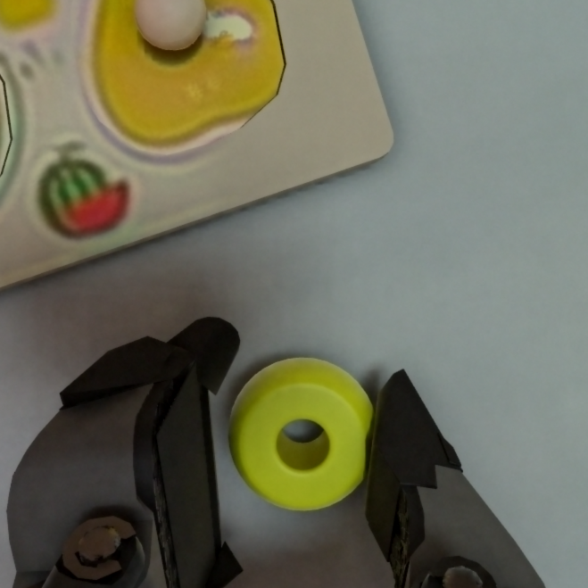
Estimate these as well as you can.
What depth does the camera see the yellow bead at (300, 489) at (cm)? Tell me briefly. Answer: 11.7 cm from the camera.
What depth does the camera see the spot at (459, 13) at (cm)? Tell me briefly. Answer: 13.7 cm from the camera.
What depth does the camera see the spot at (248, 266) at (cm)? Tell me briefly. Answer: 14.2 cm from the camera.
